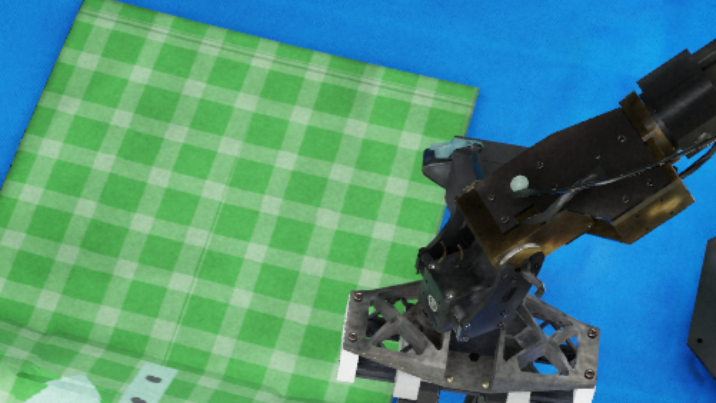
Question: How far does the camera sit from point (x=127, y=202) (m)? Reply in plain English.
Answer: I'd say 1.99 metres.

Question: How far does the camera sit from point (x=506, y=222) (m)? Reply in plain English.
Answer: I'd say 1.58 metres.

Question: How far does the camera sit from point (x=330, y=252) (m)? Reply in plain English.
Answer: I'd say 1.98 metres.

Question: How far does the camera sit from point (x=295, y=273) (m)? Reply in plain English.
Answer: I'd say 1.97 metres.

